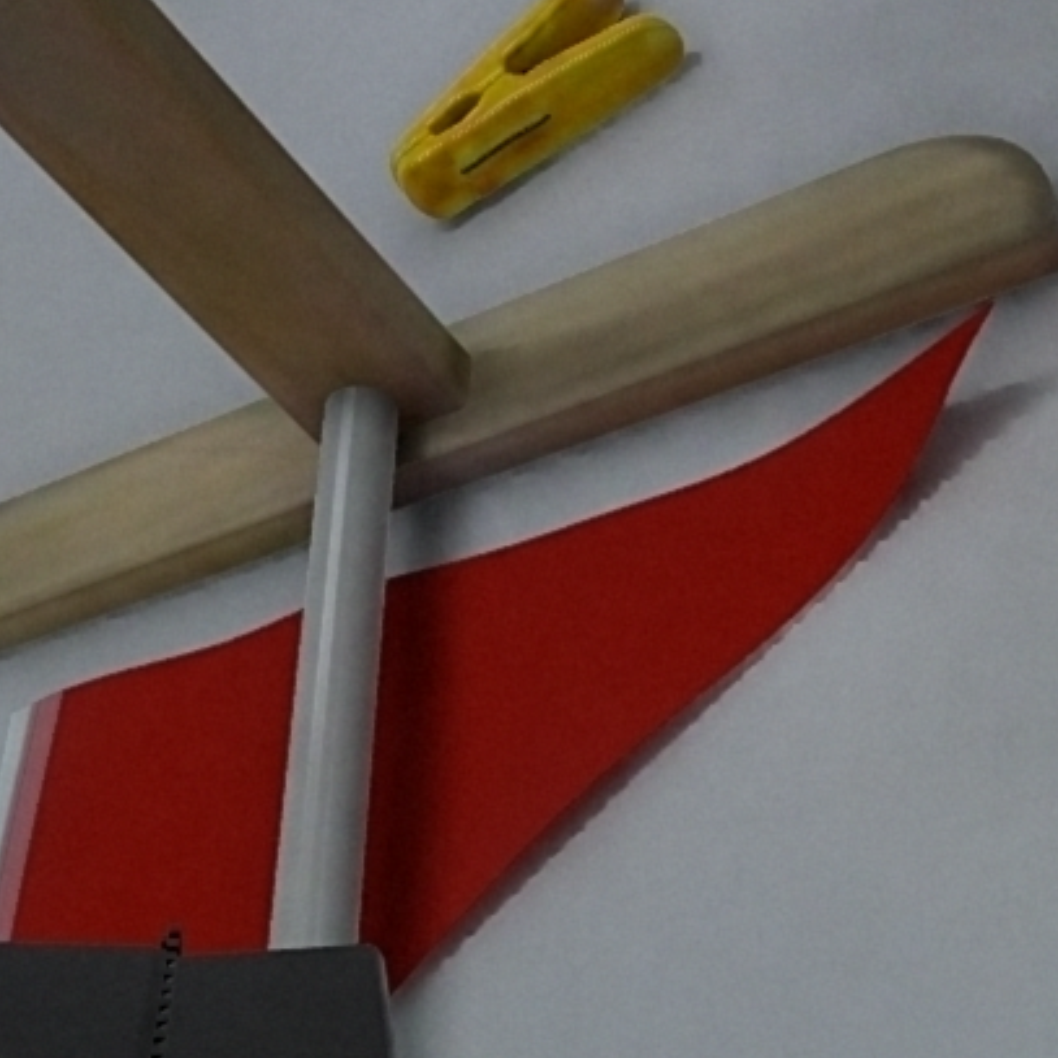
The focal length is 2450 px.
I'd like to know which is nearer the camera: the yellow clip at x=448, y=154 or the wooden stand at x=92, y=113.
the wooden stand
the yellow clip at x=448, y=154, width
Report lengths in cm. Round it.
around 2 cm
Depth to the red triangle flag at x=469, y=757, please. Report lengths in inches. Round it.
around 14 in
